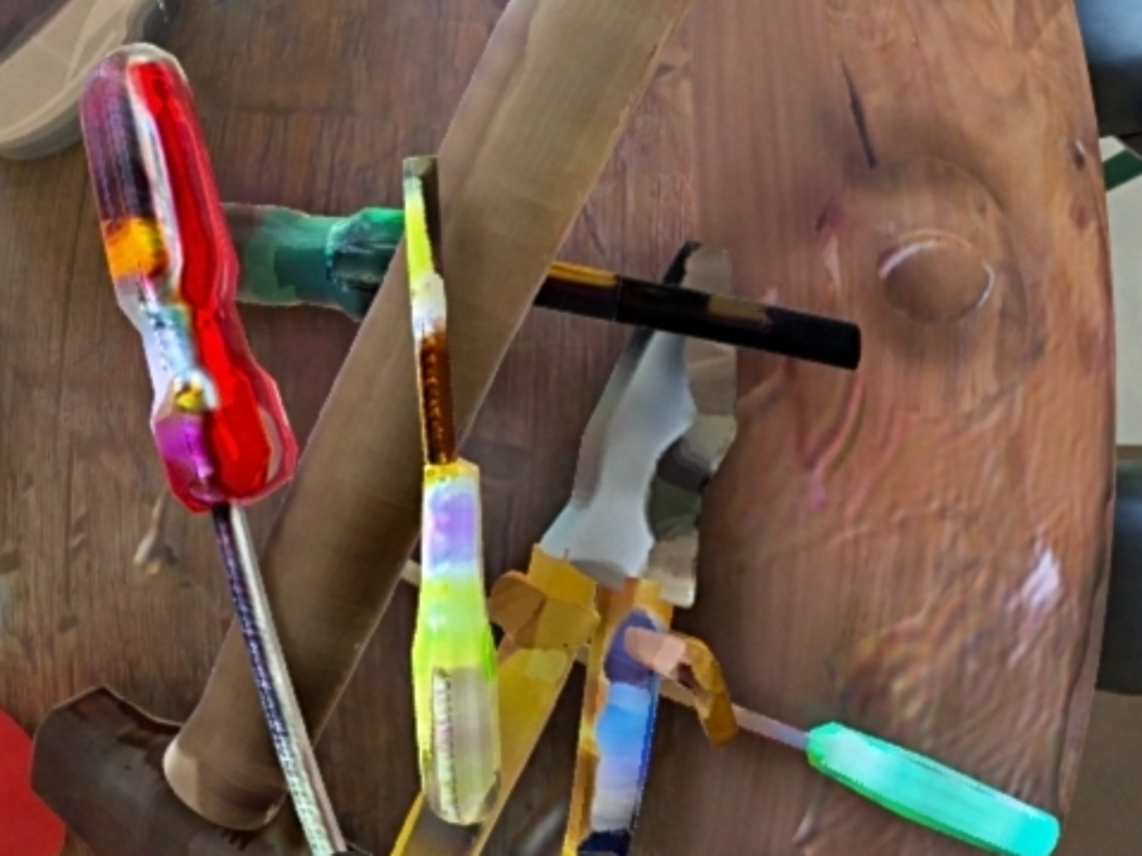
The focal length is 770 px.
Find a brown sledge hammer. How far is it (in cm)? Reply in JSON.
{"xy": [611, 27], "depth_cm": 11.2}
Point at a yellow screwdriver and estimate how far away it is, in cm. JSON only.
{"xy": [458, 640], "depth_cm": 12.2}
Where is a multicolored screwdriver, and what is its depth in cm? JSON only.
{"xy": [134, 132], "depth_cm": 13.1}
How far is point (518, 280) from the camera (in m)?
0.122
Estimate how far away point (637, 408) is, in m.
0.153
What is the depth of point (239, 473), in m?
0.126
